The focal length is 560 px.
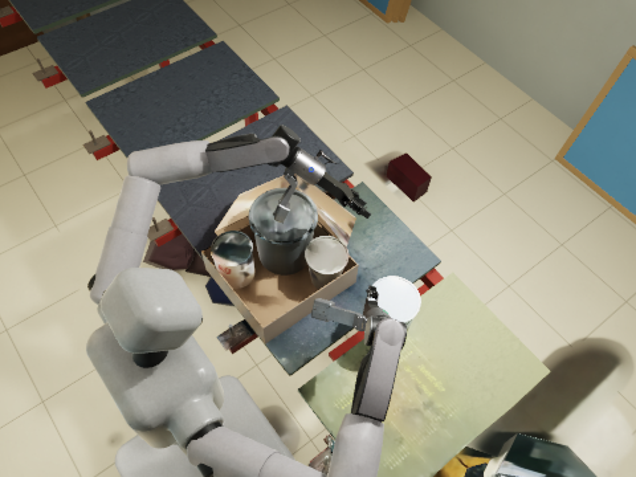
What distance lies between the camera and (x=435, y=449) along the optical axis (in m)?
1.461

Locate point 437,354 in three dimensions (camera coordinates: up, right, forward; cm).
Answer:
(-33.1, 34.3, 160.0)

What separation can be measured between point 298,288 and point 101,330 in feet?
2.107

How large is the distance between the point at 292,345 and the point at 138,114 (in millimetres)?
1061

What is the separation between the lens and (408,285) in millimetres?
1488

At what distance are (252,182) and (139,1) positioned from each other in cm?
110.4

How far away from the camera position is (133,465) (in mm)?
1996

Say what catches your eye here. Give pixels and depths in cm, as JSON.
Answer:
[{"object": "lidded container", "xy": [236, 244], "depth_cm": 161.1}, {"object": "metal block", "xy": [231, 341], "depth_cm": 162.4}]

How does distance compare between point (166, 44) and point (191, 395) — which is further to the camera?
point (166, 44)

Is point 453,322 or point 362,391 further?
point 453,322

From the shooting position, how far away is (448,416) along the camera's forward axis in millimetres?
1507

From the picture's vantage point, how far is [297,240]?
1.542 metres

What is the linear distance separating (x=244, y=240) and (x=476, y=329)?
0.725m

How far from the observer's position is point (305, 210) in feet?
5.296

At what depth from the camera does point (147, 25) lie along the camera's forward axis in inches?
92.08

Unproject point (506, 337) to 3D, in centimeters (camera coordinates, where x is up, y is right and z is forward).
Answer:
(-28.9, 55.2, 163.4)

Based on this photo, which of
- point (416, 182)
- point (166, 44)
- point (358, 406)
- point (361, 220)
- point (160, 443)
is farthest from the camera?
point (416, 182)

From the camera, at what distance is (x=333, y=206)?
1.778 m
